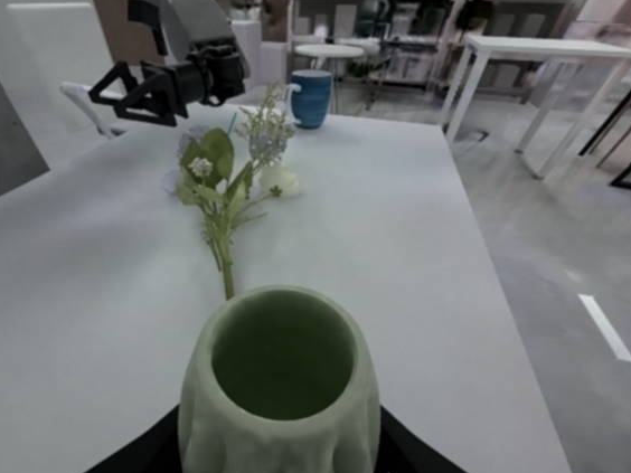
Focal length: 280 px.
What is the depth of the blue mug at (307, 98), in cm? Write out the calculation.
Physical size ≈ 11.6 cm
Opposite edges: (304, 129), (310, 69)
Apparent size = √((310 − 304)² + (129 − 69)²) = 60 px
Distance from the camera = focal length × physical size ÷ apparent size = 280 × 11.6 ÷ 60 = 54.1 cm
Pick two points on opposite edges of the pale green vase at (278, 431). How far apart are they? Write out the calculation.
Physical size ≈ 4.5 cm
Opposite edges: (177, 431), (380, 431)
Apparent size = 380 − 177 = 203 px
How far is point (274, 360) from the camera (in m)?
0.101
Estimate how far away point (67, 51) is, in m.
1.377
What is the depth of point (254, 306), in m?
0.065
